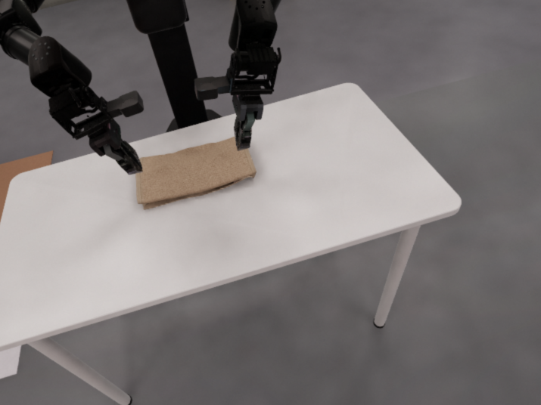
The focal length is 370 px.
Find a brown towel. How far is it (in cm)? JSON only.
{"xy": [192, 179], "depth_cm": 105.1}
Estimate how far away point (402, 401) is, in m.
1.318
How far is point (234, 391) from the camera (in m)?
1.421
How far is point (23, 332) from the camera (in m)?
0.851
